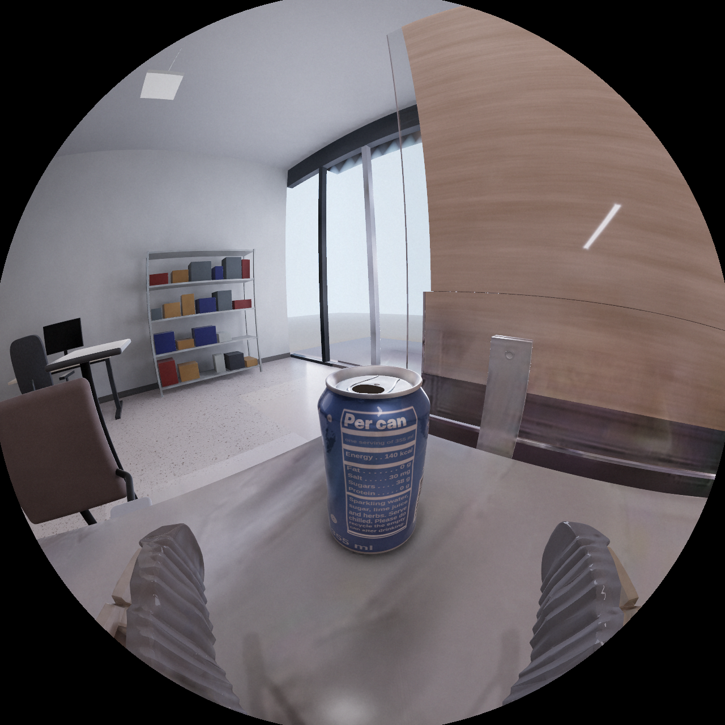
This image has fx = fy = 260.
Is the camera more than 0.068 m away from the soda can at (393, 442)? Answer yes or no.

yes

Please report the distance between the lens and the chair at (92, 453). Measure in m.

The camera is 0.360 m from the chair at (92, 453).

Find the depth of the spot at (479, 596). Measure in m.

That's 0.098 m.

Now find how far the soda can at (393, 442) is from the chair at (92, 453). Measure in m.

Around 0.772 m.

Say which is more distant from the camera: the spot at (255, 571) or the spot at (318, 502).

The spot at (318, 502) is further away.

In this picture, how far from the camera is the spot at (163, 486) (m)?

It's 1.152 m away.

Need depth of the spot at (583, 467) from the camera. Measure in m.

Estimated at 0.500 m.

